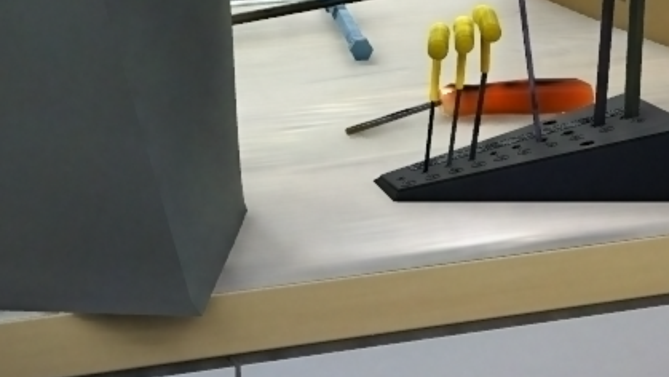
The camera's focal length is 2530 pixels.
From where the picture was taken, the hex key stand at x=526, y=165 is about 5.6 feet away.
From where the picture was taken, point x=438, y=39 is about 5.5 feet away.
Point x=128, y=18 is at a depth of 4.8 feet.
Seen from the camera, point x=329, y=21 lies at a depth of 7.5 feet.
